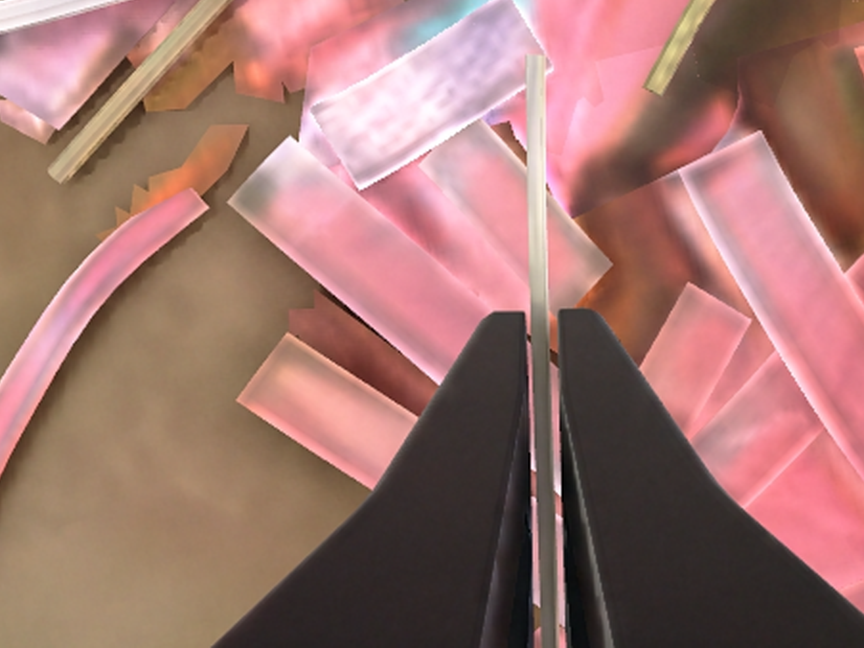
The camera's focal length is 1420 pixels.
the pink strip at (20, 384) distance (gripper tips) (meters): 0.12
